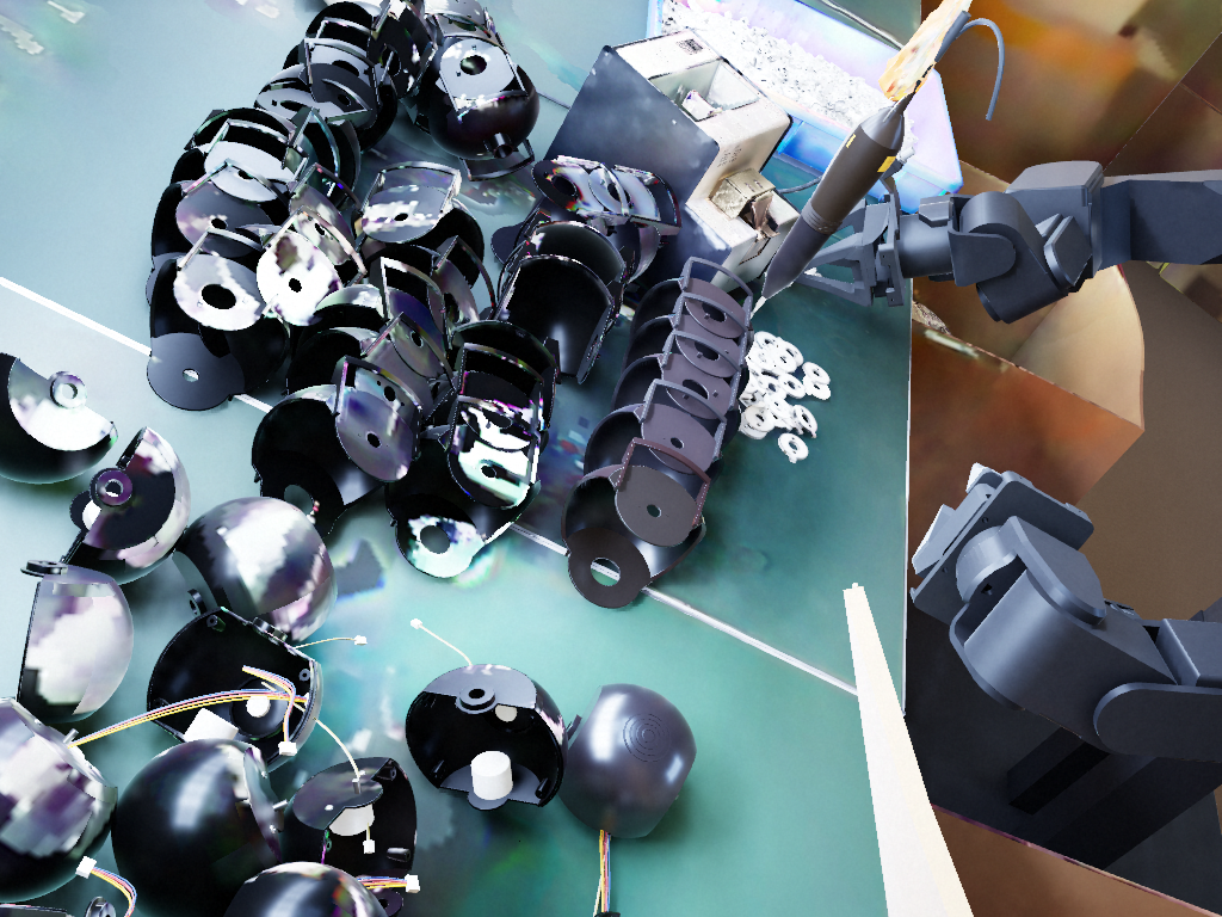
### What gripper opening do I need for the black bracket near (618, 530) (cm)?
11.3

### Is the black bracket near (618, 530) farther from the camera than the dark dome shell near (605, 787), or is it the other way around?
black bracket

